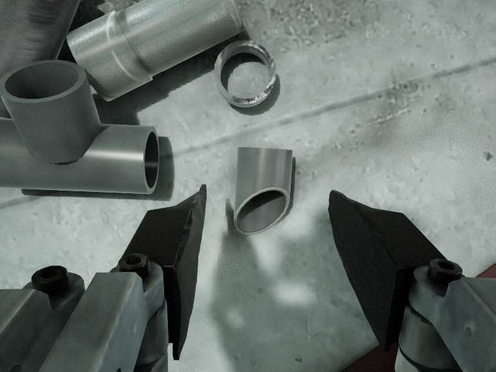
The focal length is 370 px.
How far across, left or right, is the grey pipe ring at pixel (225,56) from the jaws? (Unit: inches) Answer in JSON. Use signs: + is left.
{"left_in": 0.6}

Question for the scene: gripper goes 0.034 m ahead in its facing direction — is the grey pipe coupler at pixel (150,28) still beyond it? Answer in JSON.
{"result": false}

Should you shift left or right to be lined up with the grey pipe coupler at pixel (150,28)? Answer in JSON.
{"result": "left"}

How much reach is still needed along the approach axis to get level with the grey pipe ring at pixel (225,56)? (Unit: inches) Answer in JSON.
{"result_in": 1.4}

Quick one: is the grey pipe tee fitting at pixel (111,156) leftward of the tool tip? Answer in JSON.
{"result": true}

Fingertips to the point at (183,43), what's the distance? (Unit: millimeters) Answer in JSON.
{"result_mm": 64}

